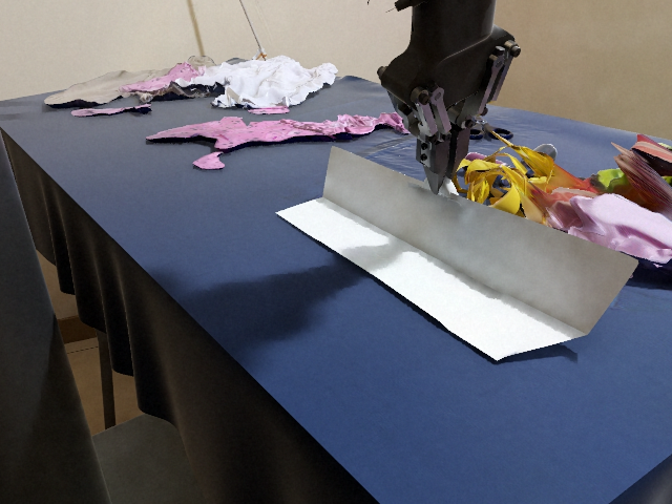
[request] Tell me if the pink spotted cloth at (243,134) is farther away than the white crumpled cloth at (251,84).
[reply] No
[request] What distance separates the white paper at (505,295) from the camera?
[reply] Roughly 43.2cm
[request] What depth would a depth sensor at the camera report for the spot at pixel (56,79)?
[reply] Roughly 157.8cm
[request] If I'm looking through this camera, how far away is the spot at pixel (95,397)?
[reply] Roughly 161.4cm
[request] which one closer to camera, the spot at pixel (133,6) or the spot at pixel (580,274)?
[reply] The spot at pixel (580,274)
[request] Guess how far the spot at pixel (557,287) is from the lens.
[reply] Roughly 39.8cm
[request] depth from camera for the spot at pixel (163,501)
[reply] Roughly 94.9cm
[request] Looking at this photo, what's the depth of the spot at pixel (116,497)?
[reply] Roughly 96.1cm
